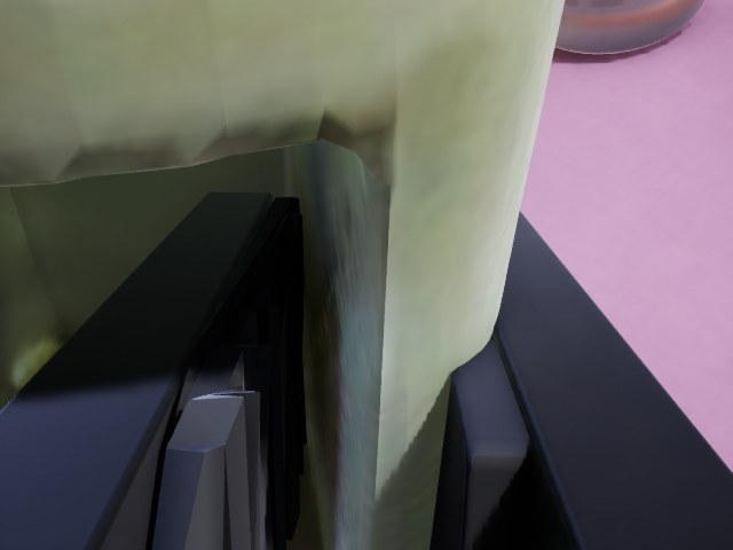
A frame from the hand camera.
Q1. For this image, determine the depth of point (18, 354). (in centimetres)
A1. 11.6 cm.

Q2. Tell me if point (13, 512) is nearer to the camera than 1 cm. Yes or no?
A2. No.

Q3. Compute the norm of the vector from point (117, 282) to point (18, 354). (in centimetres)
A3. 1.7 cm.

